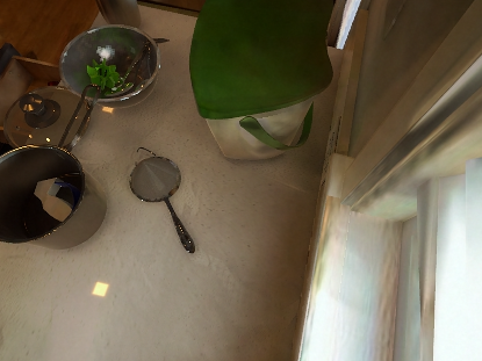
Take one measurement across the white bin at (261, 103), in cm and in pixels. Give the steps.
Actual size ≈ 20.4 cm
Edges: (189, 68), (331, 68)
Apparent size = 331 − 189 = 142 px
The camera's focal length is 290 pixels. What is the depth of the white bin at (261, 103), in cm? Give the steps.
Distance from the camera = focal length × actual size ÷ apparent size = 290 × 20.4 ÷ 142 = 41.7 cm
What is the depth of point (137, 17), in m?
0.690
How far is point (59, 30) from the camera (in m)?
1.851
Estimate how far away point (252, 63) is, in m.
0.418
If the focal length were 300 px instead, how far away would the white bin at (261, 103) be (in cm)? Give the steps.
Distance from the camera = focal length × actual size ÷ apparent size = 300 × 20.4 ÷ 142 = 43.1 cm
